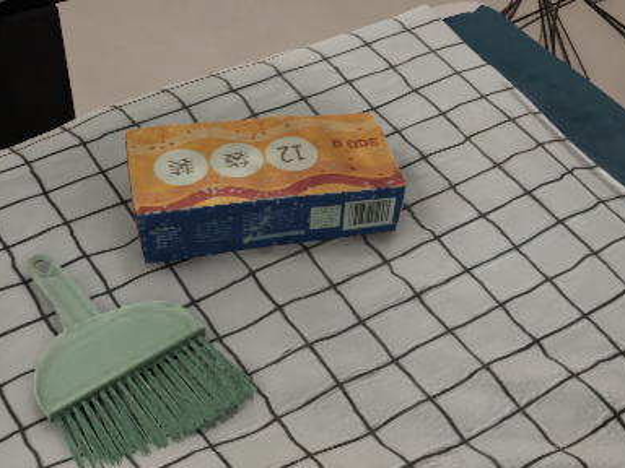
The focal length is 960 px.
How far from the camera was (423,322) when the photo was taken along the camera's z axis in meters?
0.694

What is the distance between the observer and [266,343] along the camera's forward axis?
2.194ft

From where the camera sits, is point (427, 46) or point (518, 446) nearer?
point (518, 446)

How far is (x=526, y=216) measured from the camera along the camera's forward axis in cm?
76.9

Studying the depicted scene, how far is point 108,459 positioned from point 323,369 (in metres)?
0.153

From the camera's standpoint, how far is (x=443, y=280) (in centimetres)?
72.1

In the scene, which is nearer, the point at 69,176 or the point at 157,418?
the point at 157,418

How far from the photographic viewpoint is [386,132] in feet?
2.731

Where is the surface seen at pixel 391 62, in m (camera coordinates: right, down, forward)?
(0.074, -0.160, 0.899)

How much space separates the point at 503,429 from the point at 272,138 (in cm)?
27.9

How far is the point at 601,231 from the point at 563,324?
0.101 m

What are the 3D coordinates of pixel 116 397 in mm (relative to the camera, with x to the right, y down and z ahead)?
(-128, 106, 627)

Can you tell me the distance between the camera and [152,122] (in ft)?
2.697

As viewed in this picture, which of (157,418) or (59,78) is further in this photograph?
(59,78)

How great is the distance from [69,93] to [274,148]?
0.361 metres

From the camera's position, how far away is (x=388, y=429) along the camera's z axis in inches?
24.84

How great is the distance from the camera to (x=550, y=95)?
34.77 inches
